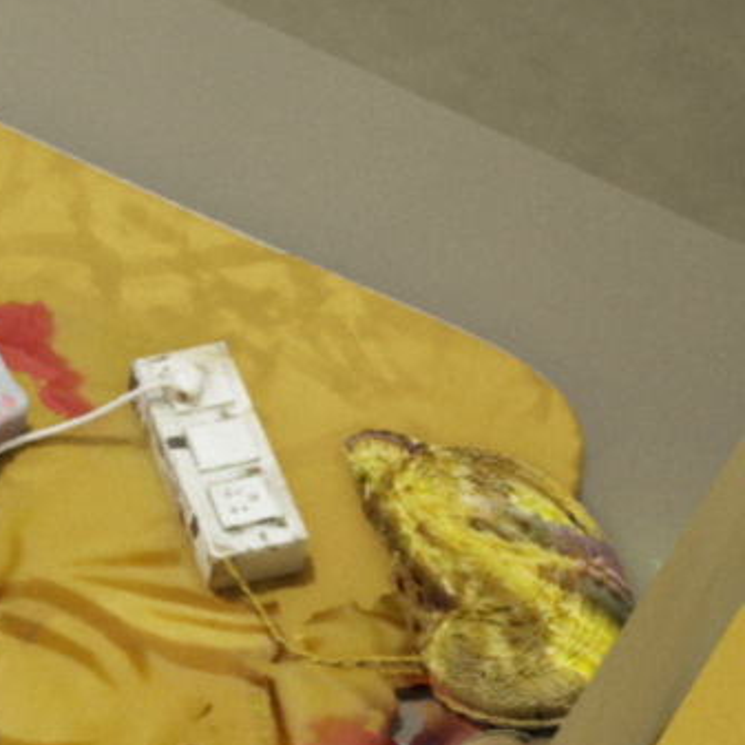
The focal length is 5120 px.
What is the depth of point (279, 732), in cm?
416.2
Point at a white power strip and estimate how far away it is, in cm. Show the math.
Pixel: (244, 525)
Opposite edges: (166, 486), (269, 443)
Span in the image = √((269 - 166)² + (486 - 443)²) = 112 px
True span ≈ 9.4 cm
Distance = focal length × true span / span in the image = 5120 × 9.4 / 112 = 429.7 cm
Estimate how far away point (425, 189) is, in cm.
454.8
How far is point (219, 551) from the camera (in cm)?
422.2
